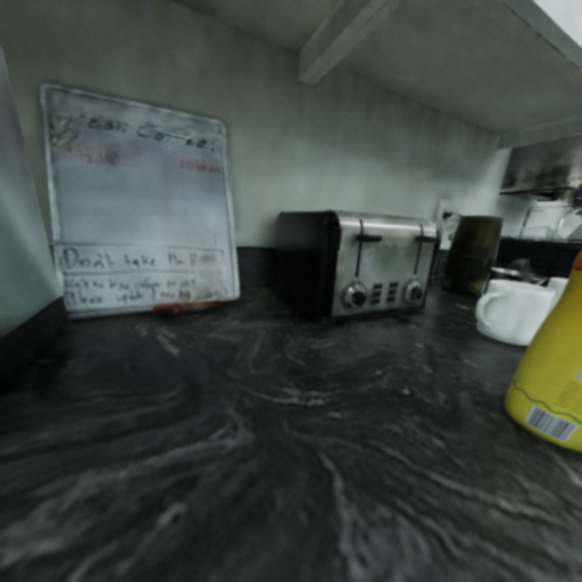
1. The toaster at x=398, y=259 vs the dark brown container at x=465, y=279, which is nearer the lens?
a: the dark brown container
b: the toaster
b: the toaster
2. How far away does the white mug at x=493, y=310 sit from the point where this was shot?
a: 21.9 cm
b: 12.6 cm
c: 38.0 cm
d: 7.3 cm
c: 38.0 cm
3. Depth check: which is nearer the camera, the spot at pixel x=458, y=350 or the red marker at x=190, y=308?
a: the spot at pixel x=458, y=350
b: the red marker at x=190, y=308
a: the spot at pixel x=458, y=350
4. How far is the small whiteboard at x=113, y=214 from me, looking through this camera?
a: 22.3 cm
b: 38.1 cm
b: 38.1 cm
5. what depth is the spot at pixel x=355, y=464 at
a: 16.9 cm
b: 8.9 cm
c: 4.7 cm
a: 16.9 cm
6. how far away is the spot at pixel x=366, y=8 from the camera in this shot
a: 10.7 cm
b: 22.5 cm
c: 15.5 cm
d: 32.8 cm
d: 32.8 cm
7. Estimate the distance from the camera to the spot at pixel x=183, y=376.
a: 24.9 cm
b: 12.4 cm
a: 24.9 cm
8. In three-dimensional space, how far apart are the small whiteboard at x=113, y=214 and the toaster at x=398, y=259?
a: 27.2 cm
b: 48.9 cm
b: 48.9 cm
